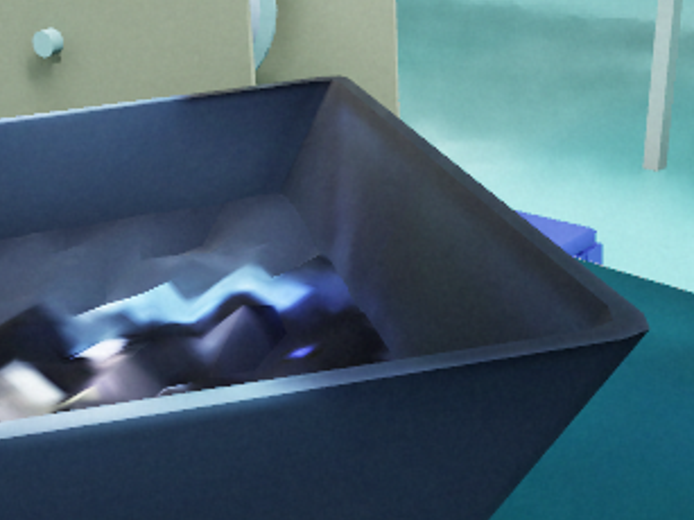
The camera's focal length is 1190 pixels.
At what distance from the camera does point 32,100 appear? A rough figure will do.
0.32m

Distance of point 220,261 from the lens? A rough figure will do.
0.21m

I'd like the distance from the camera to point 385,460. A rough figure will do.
0.12m

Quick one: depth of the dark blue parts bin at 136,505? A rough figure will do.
0.11m

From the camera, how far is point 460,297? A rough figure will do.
0.16m

